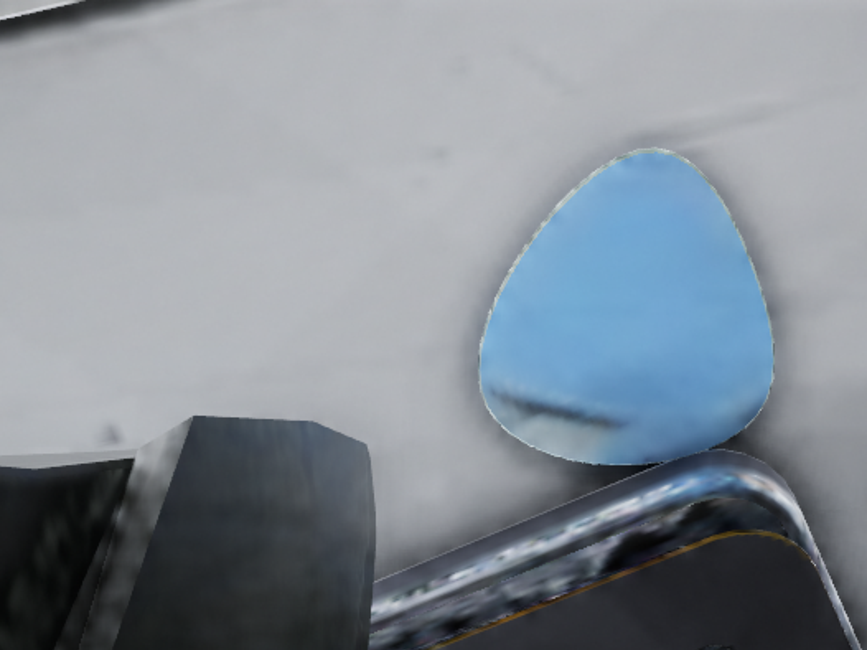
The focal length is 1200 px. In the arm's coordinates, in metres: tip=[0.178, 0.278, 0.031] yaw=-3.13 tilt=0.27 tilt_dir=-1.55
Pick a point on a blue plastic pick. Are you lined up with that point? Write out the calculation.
Blue plastic pick: pixel (683, 363)
Going straight down, the gripper lands at: (608, 298)
Offset right in the picture ≈ 0.009 m
Offset up in the picture ≈ -0.007 m
Picture right, in the arm's axes = (cos(yaw), sin(yaw)) = (cos(-3.13), sin(-3.13)) = (-1.000, -0.012)
Picture up, in the arm's axes = (-sin(yaw), cos(yaw)) = (0.012, -1.000)
Move = offset right * picture right + offset up * picture up = 0.009 * (-1.000, -0.012) + (-0.007) * (0.012, -1.000) = (-0.009, 0.007) m
Goal = tip + move = (0.178, 0.278) + (-0.009, 0.007) = (0.169, 0.285) m
Distance to move = sqrt((-0.009)^2 + 0.007^2) = 0.011 m
Lined up (within 0.02 m)? 0.011 < 0.02, so yes
